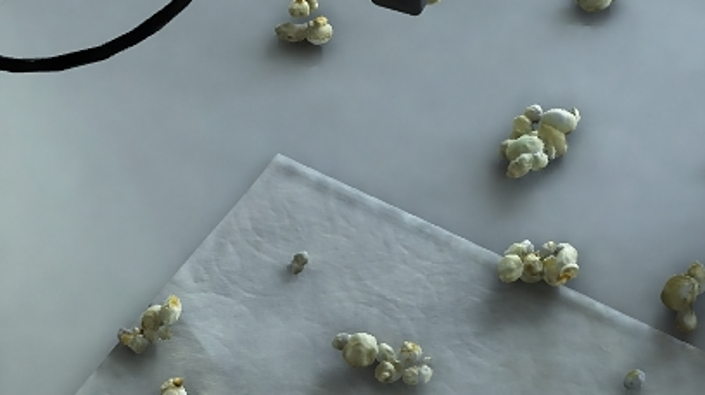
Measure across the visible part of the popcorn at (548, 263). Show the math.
True size ≈ 3.1 cm
Edges: (501, 260), (576, 265)
Size in pixels = √((576 − 501)² + (265 − 260)²) = 75 px
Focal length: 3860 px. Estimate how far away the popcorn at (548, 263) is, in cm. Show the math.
Depth = focal length × true size ÷ size in pixels = 3860 × 3.1 ÷ 75 = 159.5 cm
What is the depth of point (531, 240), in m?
1.602
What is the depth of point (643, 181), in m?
1.625
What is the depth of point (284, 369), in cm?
155.1
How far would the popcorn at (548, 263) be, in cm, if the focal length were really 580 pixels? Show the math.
Depth = focal length × true size ÷ size in pixels = 580 × 3.1 ÷ 75 = 24.0 cm
